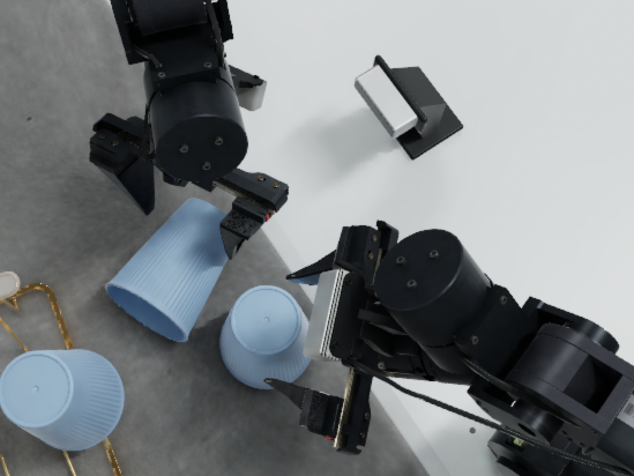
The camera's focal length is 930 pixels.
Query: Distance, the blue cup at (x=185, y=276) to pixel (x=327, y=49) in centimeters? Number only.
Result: 28.0
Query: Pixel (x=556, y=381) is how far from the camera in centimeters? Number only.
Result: 54.3
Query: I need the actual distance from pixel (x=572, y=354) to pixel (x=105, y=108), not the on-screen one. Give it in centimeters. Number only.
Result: 52.3
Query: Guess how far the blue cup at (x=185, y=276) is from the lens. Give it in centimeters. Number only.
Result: 77.2
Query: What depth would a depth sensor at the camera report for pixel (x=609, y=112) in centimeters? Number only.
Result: 89.6
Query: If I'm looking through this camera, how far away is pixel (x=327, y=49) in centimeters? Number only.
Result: 90.4
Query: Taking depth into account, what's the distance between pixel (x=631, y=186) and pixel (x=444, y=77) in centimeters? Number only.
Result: 20.2
